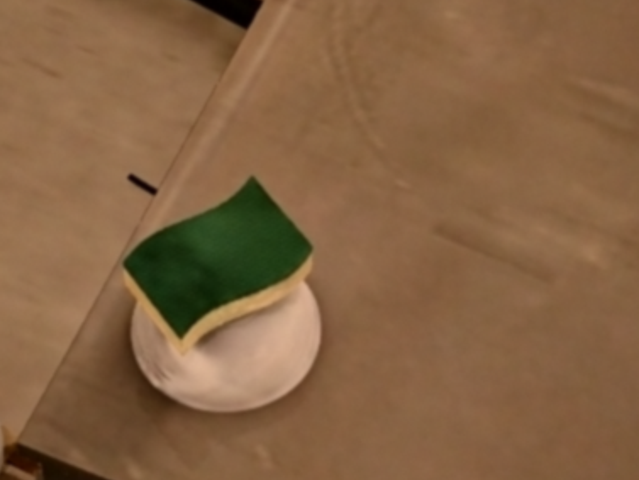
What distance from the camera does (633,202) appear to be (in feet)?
6.774

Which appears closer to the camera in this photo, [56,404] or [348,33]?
[56,404]

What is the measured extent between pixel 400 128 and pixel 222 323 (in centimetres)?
24.3

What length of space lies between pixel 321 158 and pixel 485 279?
149 mm

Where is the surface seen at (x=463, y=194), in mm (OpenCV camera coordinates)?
(100, -32, 2068)

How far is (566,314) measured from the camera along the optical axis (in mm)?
2018

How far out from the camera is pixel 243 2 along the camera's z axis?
10.133ft

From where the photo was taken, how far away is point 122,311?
2019 millimetres

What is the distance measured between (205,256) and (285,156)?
0.582 ft

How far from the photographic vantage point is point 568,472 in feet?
6.419

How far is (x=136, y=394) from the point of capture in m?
1.986

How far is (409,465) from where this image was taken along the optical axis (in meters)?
1.959

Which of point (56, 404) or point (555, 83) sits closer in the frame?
point (56, 404)

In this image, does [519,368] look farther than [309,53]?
No

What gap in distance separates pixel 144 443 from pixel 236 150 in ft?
0.784

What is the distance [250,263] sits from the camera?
192.6 cm

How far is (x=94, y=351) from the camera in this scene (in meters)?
2.003

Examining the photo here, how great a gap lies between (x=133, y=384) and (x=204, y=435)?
6.2cm

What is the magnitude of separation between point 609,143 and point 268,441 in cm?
33.5

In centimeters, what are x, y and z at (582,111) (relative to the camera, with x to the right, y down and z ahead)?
(18.6, -9.1, 210.4)

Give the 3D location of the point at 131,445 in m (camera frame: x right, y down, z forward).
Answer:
(-0.125, 0.136, 1.966)
